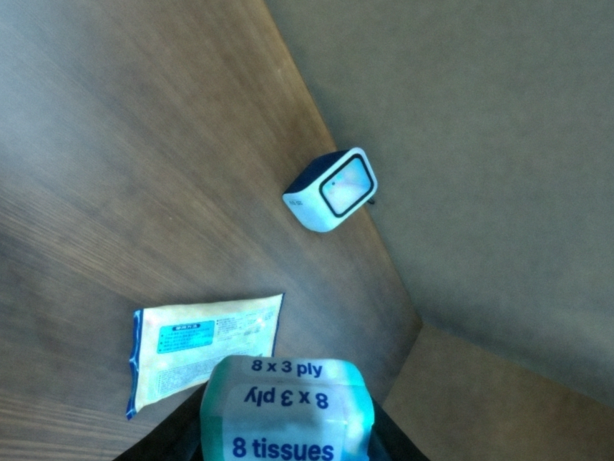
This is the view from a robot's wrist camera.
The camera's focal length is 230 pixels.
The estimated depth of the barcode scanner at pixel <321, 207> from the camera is 34.7 cm.
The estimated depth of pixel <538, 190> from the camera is 30.4 cm.
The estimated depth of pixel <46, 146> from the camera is 18.3 cm.
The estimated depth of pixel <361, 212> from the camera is 51.8 cm.
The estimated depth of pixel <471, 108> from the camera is 27.6 cm.
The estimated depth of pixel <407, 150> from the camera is 36.2 cm.
